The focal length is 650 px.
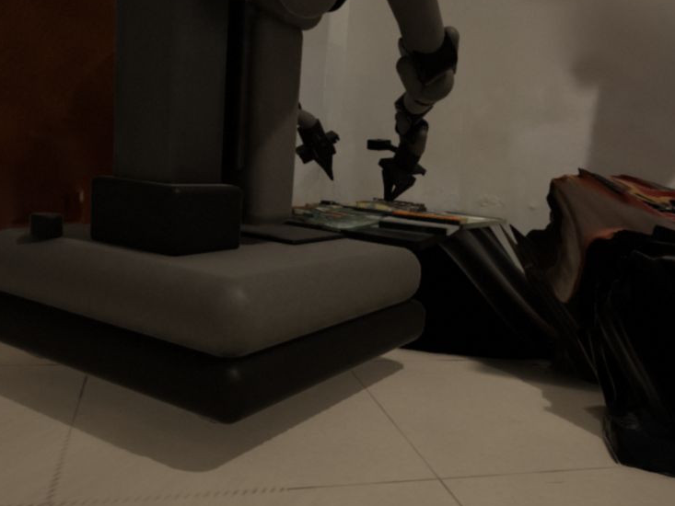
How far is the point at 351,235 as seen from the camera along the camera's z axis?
1.13 metres

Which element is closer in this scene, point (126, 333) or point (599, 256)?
point (126, 333)

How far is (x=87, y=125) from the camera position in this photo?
1272mm

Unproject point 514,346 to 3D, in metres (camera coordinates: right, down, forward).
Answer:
(0.319, 0.169, 1.165)

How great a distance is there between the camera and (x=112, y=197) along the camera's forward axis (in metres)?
0.84

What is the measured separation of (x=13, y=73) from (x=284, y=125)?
534mm

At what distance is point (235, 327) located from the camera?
0.68 meters

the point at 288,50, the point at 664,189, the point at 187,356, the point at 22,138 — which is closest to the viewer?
the point at 187,356

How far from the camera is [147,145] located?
81.6 cm

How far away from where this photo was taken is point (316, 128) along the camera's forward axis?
4.962 ft

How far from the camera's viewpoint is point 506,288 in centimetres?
123.9

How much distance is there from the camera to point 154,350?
72.5 centimetres

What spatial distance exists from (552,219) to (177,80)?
0.63m

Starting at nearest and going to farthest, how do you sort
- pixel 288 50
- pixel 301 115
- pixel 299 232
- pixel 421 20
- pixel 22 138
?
pixel 288 50
pixel 421 20
pixel 299 232
pixel 22 138
pixel 301 115

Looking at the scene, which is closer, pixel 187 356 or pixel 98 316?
pixel 187 356

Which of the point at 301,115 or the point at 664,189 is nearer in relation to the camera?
the point at 664,189

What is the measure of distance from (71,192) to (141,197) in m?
0.53

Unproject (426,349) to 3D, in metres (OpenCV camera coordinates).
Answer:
(0.162, 0.175, 1.172)

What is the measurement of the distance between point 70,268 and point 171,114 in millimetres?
222

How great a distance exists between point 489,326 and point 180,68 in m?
0.68

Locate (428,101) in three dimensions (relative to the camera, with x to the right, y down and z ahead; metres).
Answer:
(0.161, -0.268, 1.167)

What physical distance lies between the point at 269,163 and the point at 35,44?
55.1cm

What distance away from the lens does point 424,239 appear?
108.4 centimetres
